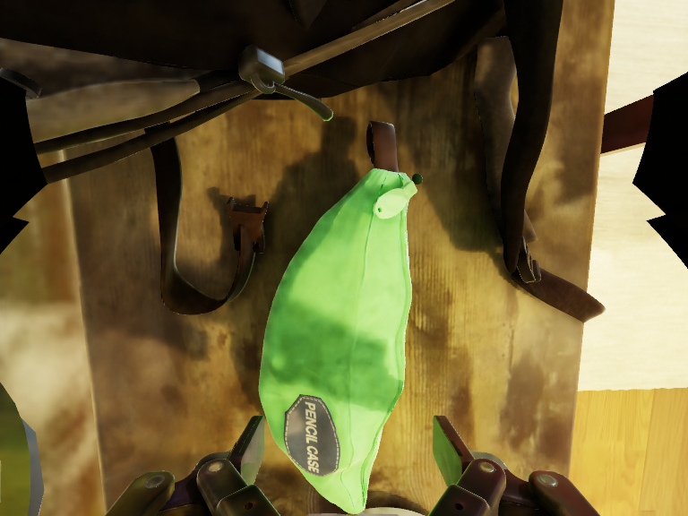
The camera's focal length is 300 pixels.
From where the picture was taken, pixel (622, 232) is about 956 millimeters away.
From where the picture was taken, pixel (642, 13) is about 874 millimeters away.
From where the picture was taken, pixel (448, 382) is about 216 millimeters away.
